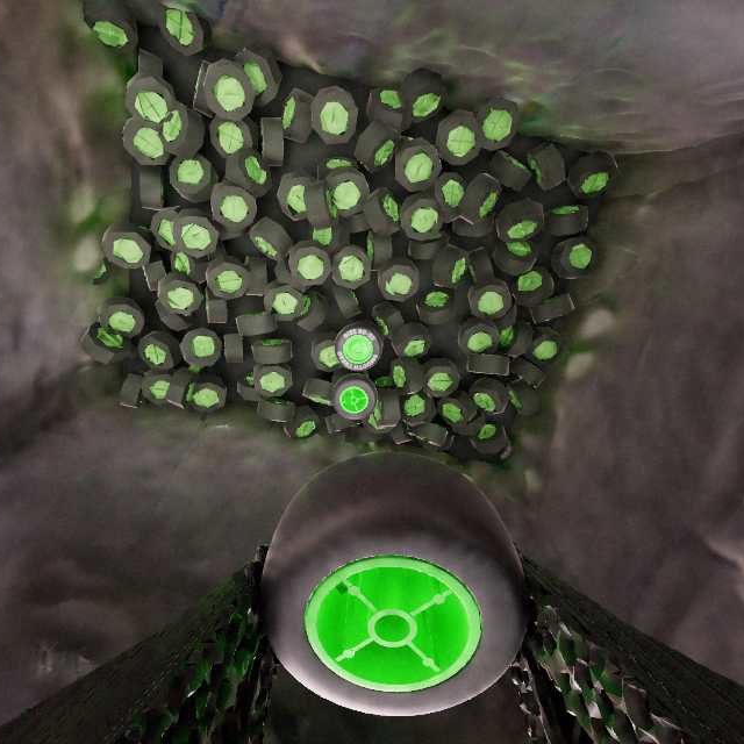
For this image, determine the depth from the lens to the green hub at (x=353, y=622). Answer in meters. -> about 0.080 m
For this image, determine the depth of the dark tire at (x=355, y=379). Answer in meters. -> about 0.439 m
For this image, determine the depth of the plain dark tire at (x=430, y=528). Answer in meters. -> about 0.066 m
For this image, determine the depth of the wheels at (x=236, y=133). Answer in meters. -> about 0.423 m
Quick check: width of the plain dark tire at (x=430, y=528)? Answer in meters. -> about 0.046 m
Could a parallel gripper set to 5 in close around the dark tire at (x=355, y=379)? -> yep
